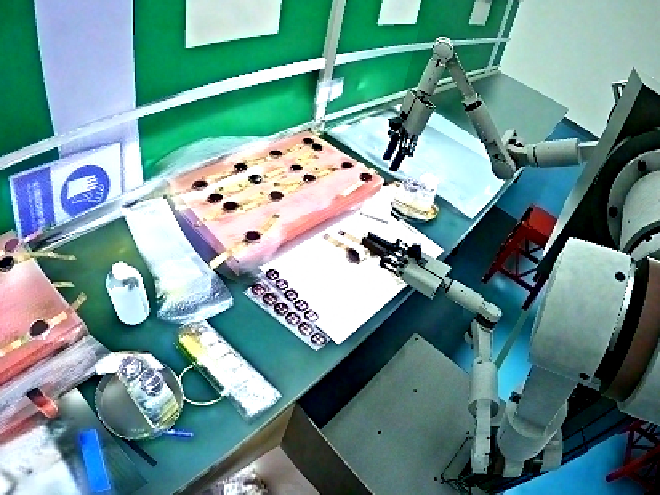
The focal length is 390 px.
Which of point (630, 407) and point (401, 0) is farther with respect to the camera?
point (401, 0)

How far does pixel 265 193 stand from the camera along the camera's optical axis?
0.967 meters

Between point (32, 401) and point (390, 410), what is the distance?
0.929 metres

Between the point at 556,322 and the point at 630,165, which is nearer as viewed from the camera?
the point at 556,322

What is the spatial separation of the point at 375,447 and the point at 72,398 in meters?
0.786

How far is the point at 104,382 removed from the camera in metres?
0.598

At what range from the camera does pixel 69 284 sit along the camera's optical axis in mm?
651

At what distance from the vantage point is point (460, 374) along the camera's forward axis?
1.214 m

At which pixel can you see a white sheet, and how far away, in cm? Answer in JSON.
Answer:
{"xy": [319, 265], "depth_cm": 92.3}

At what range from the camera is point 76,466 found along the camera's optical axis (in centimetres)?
48.3

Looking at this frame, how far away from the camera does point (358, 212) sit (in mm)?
1091

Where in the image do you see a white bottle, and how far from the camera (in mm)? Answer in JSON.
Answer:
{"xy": [132, 308], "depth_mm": 662}

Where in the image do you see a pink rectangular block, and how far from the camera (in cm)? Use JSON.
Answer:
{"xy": [218, 148], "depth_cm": 102.3}

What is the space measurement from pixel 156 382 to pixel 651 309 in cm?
59.2

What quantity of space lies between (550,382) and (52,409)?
72.0cm

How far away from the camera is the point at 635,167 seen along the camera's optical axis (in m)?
0.293

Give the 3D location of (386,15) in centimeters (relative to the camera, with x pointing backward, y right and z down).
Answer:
(-127.8, 23.1, -86.7)

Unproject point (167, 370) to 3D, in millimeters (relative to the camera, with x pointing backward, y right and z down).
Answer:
(-647, -293, 230)

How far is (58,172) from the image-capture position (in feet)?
2.280

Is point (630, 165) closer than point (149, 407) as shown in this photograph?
Yes
